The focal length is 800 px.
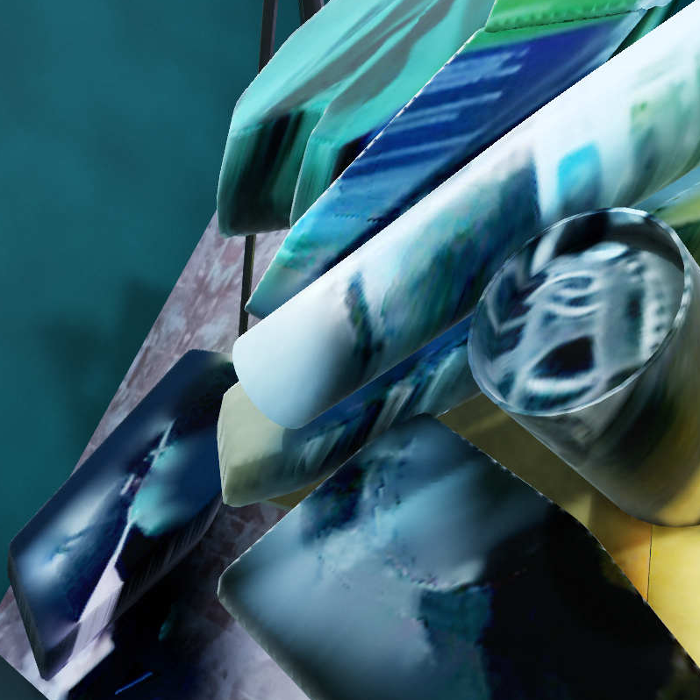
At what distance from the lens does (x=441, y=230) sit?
0.38 meters

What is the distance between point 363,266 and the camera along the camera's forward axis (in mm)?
399

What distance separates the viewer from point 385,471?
0.45m

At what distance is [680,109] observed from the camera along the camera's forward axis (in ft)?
1.08

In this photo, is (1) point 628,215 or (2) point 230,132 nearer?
(1) point 628,215

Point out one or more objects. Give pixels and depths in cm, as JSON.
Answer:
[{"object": "rolled white banner", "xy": [618, 141], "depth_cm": 34.1}]

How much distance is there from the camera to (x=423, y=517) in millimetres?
411

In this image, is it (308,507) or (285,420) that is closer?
(285,420)

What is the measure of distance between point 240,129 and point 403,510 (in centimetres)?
36.0

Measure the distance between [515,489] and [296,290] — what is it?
0.657 feet

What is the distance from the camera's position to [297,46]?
652 millimetres

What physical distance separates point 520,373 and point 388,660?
0.517ft

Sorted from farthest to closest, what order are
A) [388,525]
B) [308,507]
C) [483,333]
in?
[308,507]
[388,525]
[483,333]

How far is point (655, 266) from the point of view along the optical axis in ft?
1.02

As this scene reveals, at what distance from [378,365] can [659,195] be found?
161mm

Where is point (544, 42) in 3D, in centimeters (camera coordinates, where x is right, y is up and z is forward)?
(10.0, 15.9, 40.8)

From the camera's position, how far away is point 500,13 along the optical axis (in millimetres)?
425

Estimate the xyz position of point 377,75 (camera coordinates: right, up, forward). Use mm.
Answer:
(18, 179, 521)
